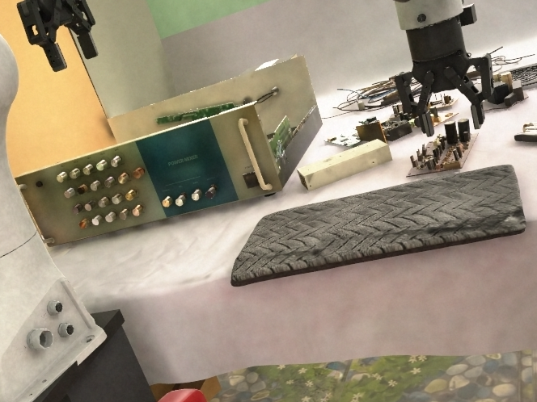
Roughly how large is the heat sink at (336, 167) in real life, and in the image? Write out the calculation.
True size: about 14.8 cm
Edge pixels: (301, 181), (389, 147)
Size in the image = sqrt((389 - 301)^2 + (181 - 147)^2) = 94 px
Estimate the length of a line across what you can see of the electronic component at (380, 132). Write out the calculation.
True size: about 9.6 cm
Edge pixels: (357, 132), (410, 132)
Size in the image = 410 - 357 = 53 px
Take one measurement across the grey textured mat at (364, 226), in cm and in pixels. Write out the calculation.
True size: about 33.8 cm
Edge pixels: (241, 249), (520, 197)
Size in the image = sqrt((520 - 241)^2 + (249 - 197)^2) = 284 px
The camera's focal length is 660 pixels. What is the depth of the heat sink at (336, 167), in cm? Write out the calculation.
Distance from the camera = focal length * true size / size in the image = 660 * 14.8 / 94 = 103.9 cm
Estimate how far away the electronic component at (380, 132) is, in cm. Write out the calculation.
Distance from the camera = focal length * true size / size in the image = 660 * 9.6 / 53 = 119.5 cm
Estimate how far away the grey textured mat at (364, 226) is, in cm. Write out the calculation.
Distance from the camera = focal length * true size / size in the image = 660 * 33.8 / 284 = 78.5 cm
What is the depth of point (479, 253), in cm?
75.6
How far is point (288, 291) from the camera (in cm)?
85.8
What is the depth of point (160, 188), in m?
1.129
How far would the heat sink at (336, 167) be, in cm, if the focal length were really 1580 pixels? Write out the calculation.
Distance from the camera = focal length * true size / size in the image = 1580 * 14.8 / 94 = 248.8 cm
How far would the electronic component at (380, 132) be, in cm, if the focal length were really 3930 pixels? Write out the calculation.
Distance from the camera = focal length * true size / size in the image = 3930 * 9.6 / 53 = 711.8 cm
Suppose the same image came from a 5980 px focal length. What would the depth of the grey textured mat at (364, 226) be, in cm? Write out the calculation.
Distance from the camera = focal length * true size / size in the image = 5980 * 33.8 / 284 = 711.7 cm
